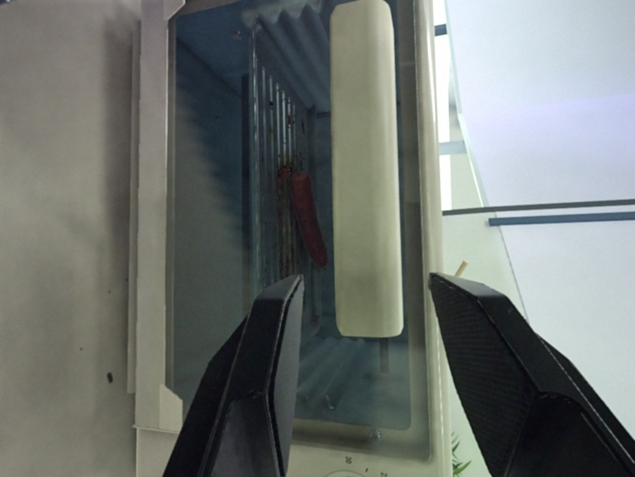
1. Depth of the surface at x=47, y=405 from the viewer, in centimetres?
15.9 cm
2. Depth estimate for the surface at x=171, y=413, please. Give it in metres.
0.169 m
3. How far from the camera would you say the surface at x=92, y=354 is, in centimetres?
18.2 cm
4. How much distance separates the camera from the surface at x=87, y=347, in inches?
7.1 in
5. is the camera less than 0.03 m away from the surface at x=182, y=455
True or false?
false
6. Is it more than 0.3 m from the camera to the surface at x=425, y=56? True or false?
false
